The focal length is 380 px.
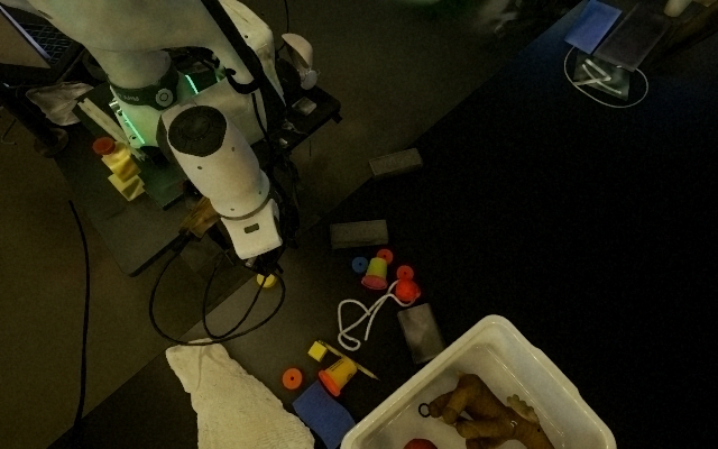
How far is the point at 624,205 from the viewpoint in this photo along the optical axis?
910 millimetres

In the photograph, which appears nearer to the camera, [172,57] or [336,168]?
[172,57]

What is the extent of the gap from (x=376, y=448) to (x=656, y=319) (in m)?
0.621

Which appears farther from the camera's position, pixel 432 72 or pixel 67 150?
pixel 432 72

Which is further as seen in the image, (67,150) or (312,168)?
(312,168)

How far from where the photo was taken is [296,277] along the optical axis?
2.666 ft

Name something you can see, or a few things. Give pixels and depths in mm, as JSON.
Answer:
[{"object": "white cord", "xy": [339, 313], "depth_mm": 772}, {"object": "grey block", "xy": [351, 232], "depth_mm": 835}]

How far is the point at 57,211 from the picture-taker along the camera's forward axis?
67.29 inches

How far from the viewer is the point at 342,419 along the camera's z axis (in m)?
0.677

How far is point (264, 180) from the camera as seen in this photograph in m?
0.543

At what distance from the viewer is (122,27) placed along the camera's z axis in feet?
1.092

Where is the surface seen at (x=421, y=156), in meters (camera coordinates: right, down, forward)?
(0.157, -0.172, 0.970)

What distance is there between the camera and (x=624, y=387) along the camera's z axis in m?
0.721

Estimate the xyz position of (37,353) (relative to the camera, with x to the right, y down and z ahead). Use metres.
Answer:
(-1.195, 0.478, 1.426)

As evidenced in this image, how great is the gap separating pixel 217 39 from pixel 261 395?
0.576 metres

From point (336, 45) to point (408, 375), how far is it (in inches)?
80.91

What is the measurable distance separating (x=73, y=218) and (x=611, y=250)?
79.16 inches

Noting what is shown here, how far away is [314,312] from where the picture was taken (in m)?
0.778
